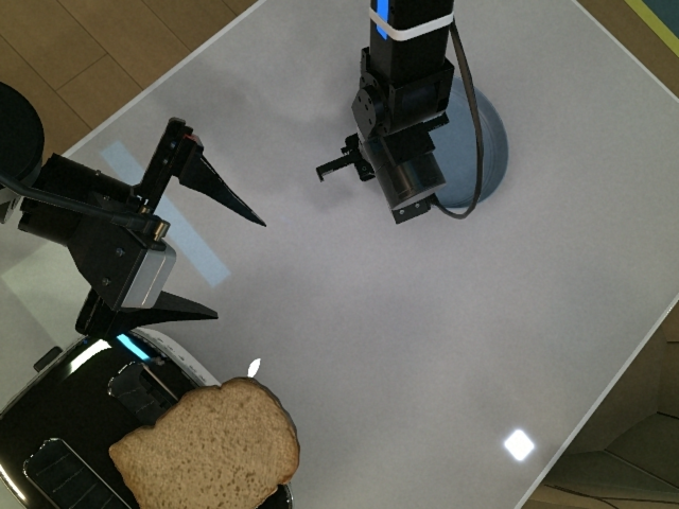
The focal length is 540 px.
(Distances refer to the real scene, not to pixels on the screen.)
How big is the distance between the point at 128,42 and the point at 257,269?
1.113 meters

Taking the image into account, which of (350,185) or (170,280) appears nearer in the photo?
(170,280)

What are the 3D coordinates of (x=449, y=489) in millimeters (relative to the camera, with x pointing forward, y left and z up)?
(727, -149, -319)

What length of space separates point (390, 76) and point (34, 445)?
453 millimetres

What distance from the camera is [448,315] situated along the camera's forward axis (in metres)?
0.768

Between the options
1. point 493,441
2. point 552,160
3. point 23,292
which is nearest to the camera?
point 23,292

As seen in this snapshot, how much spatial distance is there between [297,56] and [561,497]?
77.3 cm

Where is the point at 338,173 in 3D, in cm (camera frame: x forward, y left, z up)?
(77.3, 0.1, 11.7)

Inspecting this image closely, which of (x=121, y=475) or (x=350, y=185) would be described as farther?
(x=350, y=185)

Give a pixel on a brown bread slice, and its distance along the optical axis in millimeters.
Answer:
(261,449), 498 millimeters

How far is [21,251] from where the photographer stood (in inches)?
26.77

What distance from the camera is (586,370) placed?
0.792 m

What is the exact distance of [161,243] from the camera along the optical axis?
311 mm

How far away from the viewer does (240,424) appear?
0.497 metres

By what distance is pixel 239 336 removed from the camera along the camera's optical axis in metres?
0.711

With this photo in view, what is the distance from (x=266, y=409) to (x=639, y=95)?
798 millimetres

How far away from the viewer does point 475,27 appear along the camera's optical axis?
855 millimetres

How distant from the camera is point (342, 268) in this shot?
751 millimetres
